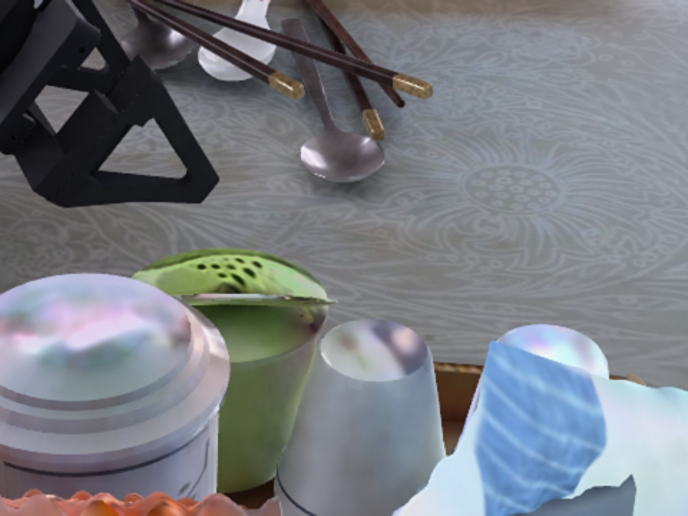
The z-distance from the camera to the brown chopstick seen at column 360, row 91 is ninety-nine centimetres.
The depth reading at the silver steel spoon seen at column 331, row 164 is ninety-four centimetres.
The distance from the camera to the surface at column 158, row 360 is sixty centimetres.
